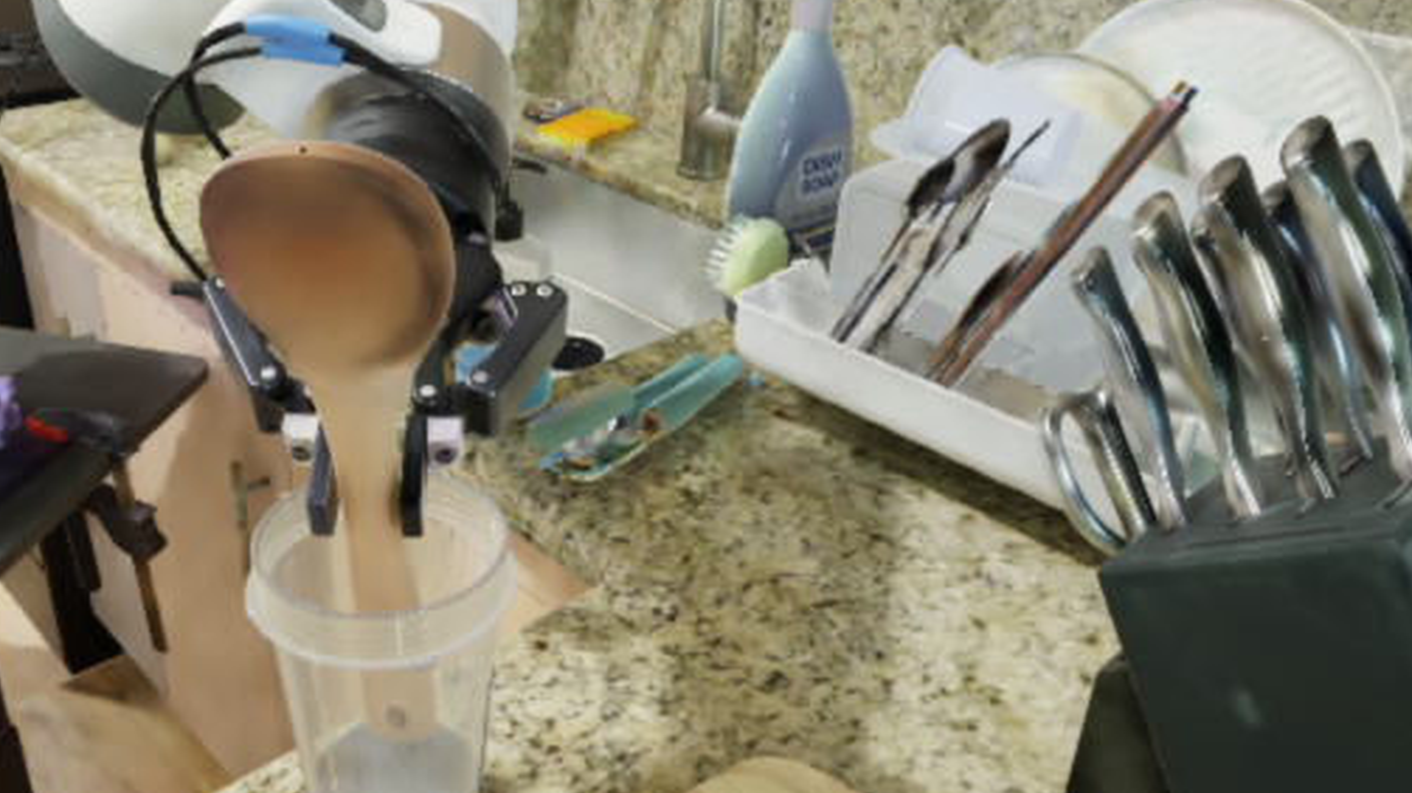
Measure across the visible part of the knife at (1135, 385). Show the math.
True size ≈ 11.6 cm
Edges: (1085, 253), (1189, 525)
Apparent size = √((1189 − 1085)² + (525 − 253)²) = 291 px
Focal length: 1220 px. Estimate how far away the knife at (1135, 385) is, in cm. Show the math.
Distance = focal length × true size ÷ apparent size = 1220 × 11.6 ÷ 291 = 48.6 cm
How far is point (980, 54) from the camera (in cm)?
111.5
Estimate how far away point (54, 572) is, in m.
1.73
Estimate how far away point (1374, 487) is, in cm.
44.3
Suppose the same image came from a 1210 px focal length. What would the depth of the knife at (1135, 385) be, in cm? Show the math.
Distance = focal length × true size ÷ apparent size = 1210 × 11.6 ÷ 291 = 48.2 cm
